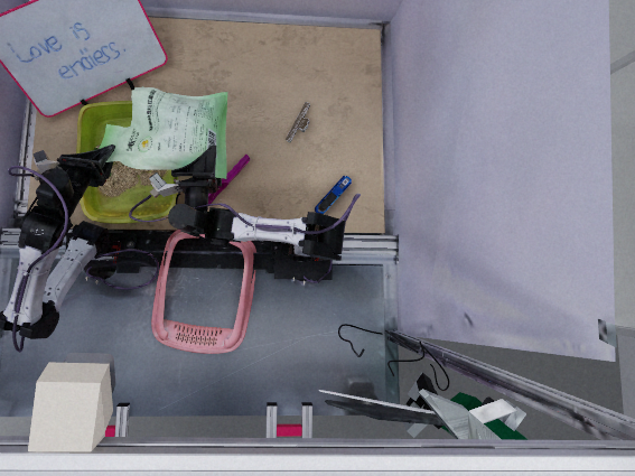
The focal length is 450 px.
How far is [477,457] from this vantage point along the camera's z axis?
1.376 ft

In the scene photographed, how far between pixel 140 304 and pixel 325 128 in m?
0.796

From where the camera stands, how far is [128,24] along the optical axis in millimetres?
1238

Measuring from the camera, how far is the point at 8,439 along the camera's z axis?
38.5 cm

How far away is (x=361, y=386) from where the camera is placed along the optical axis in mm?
1396

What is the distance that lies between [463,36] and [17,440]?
1.072 metres

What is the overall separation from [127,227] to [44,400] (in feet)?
3.456

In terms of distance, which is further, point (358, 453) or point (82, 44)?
point (82, 44)

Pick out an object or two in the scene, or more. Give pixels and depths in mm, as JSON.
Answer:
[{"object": "whiteboard", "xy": [56, 33], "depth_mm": 1170}]

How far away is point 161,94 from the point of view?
1078 millimetres

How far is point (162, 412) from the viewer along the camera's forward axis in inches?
51.45

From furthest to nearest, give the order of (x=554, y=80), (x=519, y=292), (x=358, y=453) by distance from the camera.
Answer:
(x=519, y=292) → (x=554, y=80) → (x=358, y=453)

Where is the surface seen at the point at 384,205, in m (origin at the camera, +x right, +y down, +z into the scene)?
(0.218, -0.109, 1.477)

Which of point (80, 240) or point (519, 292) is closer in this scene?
point (519, 292)

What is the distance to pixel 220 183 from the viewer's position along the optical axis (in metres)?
1.115

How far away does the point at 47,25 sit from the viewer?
114.9 centimetres

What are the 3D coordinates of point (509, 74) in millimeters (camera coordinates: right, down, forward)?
(356, -307, 838)

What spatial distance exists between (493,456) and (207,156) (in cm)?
84.4
